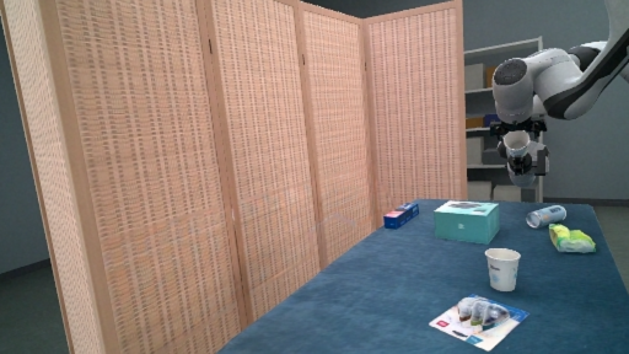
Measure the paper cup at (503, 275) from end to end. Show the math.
Actual span ≈ 10.1 cm
Endpoints: (503, 248), (503, 291)
Span in the image = 291 - 248 = 43 px
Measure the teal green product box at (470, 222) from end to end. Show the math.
Actual span ≈ 21.3 cm
Endpoints: (433, 220), (498, 224)
Span in the image = √((498 - 433)² + (224 - 220)²) = 65 px
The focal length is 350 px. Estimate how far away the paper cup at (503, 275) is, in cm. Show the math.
Distance = focal length × actual span / span in the image = 350 × 10.1 / 43 = 82.2 cm
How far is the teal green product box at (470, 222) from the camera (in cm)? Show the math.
Distance = focal length × actual span / span in the image = 350 × 21.3 / 65 = 114.7 cm
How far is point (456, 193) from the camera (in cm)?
187.1
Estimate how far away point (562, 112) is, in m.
0.797
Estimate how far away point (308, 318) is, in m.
0.781
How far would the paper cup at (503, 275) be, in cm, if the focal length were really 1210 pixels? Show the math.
Distance = focal length × actual span / span in the image = 1210 × 10.1 / 43 = 284.2 cm
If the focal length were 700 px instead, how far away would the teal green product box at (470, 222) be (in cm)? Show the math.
Distance = focal length × actual span / span in the image = 700 × 21.3 / 65 = 229.4 cm
